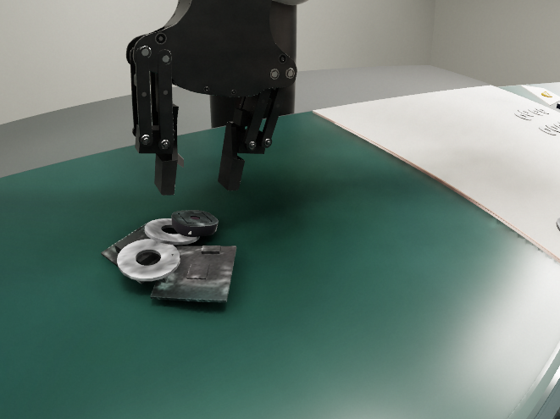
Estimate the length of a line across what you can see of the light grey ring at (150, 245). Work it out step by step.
Real size ≈ 3.3 cm
Opposite edges: (116, 259), (179, 259)
Size in pixels = 179 − 116 = 63 px
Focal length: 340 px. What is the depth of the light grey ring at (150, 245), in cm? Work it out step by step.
Depth = focal length × real size / size in pixels = 340 × 3.3 / 63 = 17.8 cm
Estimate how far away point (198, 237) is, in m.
0.196
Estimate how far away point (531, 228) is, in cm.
17.8
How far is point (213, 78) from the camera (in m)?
0.160
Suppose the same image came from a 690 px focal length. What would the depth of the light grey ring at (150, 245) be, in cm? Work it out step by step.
Depth = focal length × real size / size in pixels = 690 × 3.3 / 63 = 36.1 cm
